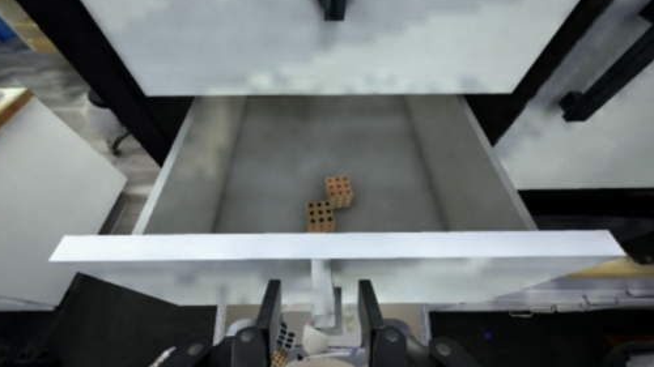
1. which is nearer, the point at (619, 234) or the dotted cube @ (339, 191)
the dotted cube @ (339, 191)
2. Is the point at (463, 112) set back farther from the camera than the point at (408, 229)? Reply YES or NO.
NO
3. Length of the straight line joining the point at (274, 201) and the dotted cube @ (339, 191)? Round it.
9 cm
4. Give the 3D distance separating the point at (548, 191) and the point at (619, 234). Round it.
17 cm
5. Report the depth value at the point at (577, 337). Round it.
139 cm
